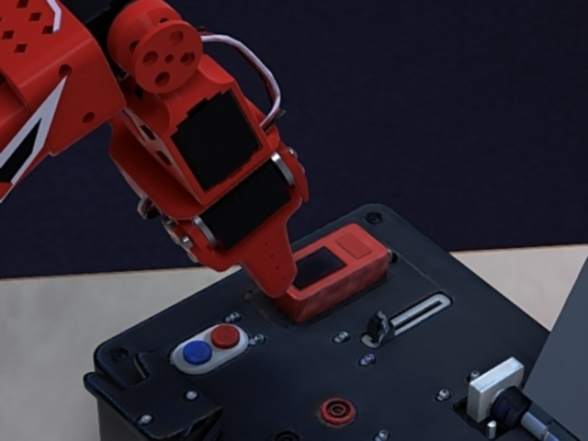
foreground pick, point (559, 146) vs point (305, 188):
point (305, 188)
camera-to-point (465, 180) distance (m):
2.06
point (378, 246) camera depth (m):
0.74
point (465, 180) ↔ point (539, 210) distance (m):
0.10
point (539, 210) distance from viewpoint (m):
2.02
